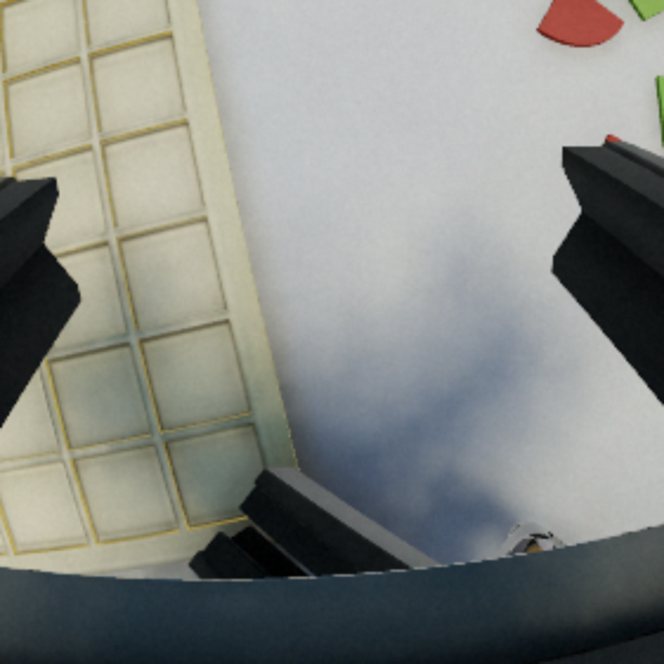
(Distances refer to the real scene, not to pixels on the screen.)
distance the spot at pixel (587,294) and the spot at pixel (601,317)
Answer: 5 mm
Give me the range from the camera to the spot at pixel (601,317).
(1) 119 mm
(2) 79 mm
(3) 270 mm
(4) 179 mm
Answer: 2
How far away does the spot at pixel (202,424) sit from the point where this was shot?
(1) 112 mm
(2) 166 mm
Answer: 2
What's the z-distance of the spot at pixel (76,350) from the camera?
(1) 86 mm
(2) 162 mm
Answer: 2
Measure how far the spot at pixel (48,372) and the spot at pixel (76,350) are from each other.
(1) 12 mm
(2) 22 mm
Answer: 1
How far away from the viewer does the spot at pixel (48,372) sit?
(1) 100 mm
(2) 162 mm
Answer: 2
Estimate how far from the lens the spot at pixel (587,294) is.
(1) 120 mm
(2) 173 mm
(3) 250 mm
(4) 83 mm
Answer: 4
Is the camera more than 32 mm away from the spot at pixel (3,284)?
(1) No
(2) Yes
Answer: 2
